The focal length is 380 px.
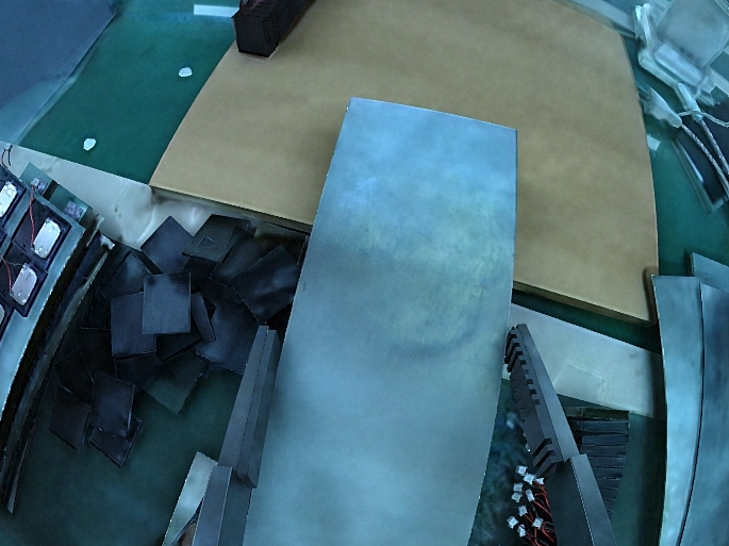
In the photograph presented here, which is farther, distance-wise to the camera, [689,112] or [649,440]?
[689,112]

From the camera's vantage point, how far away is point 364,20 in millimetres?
237

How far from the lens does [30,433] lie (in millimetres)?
152

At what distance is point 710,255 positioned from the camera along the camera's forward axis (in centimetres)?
20.8

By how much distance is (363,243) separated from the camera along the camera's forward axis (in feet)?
0.468

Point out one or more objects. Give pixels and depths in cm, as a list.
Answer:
- long grey plate [712, 497]: 14.0 cm
- black square module [49, 227]: 13.3 cm

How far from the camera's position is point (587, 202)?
0.654ft

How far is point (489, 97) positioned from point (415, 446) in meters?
0.207

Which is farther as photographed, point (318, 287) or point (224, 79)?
point (224, 79)

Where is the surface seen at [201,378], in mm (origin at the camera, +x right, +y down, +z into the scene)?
(-81, 52, 173)

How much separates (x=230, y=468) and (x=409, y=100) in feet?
0.689

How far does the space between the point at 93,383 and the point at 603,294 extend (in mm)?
280

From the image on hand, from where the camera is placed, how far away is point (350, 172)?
0.497 feet

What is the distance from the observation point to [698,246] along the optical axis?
8.25 inches

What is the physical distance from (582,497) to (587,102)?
0.846 ft

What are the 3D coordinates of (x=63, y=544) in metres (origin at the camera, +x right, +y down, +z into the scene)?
(-0.180, 0.162, 0.135)

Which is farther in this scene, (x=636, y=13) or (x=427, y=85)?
(x=636, y=13)

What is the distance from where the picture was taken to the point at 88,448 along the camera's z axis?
156mm
